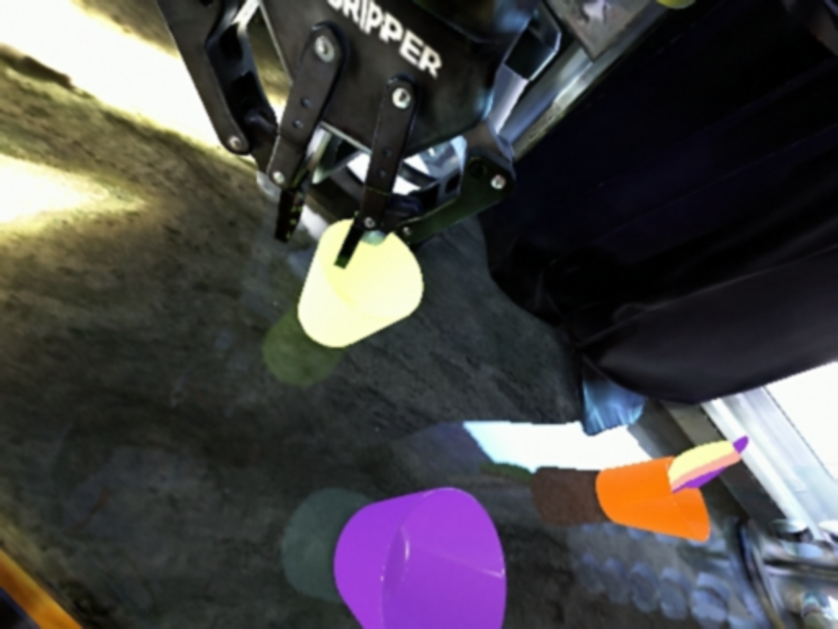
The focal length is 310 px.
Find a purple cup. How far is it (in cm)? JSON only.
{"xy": [403, 565], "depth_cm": 21.2}
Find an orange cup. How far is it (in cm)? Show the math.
Position in the image: (648, 510)
Edge pixels: (648, 530), (662, 458)
Size in the image = √((662 − 648)² + (530 − 458)²) = 73 px
Real size ≈ 7.6 cm
Depth = focal length × real size ÷ size in the image = 310 × 7.6 ÷ 73 = 32.3 cm
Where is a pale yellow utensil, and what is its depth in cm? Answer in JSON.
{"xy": [694, 462], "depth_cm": 29.0}
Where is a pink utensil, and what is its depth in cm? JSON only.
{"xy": [724, 462], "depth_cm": 26.6}
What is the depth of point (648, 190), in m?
0.378
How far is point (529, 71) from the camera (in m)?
0.238
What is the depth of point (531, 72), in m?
0.242
